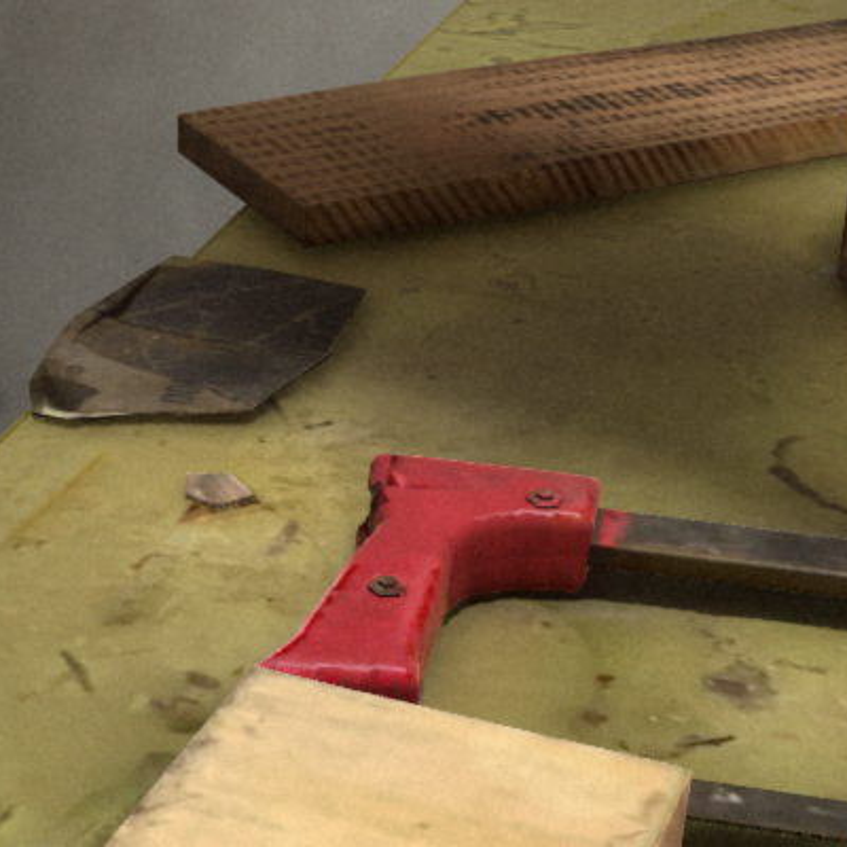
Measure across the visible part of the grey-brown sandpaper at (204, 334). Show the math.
Actual size ≈ 8.6 cm
Opposite edges: (55, 342), (346, 327)
Size in pixels = √((346 − 55)² + (342 − 327)²) = 291 px
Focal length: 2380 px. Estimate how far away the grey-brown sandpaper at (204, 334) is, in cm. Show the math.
Distance from the camera = focal length × actual size / size in pixels = 2380 × 8.6 / 291 = 70.3 cm
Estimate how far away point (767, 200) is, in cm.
83.1
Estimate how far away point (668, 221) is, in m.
0.808
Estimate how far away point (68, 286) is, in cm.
132.9
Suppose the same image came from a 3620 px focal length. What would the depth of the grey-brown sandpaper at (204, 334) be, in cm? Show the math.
Distance from the camera = focal length × actual size / size in pixels = 3620 × 8.6 / 291 = 107.0 cm
